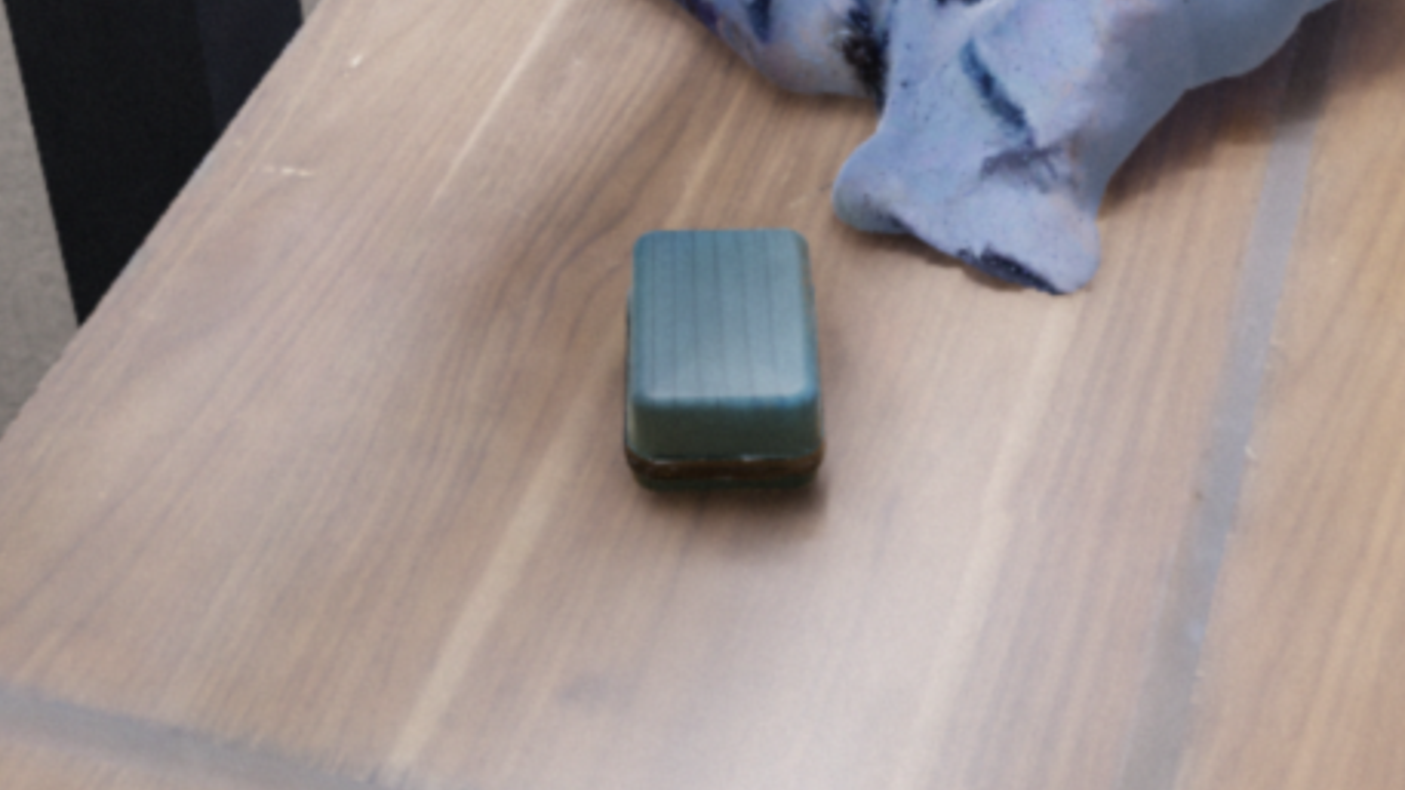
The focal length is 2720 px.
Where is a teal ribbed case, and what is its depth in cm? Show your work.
Position in the image: (708, 401)
Endpoints: (627, 344), (817, 344)
Size in pixels = 817 - 627 = 190 px
True size: about 7.5 cm
Distance = focal length * true size / size in pixels = 2720 * 7.5 / 190 = 107.4 cm
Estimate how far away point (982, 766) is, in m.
0.986
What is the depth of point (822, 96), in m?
1.275
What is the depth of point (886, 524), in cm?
107.4
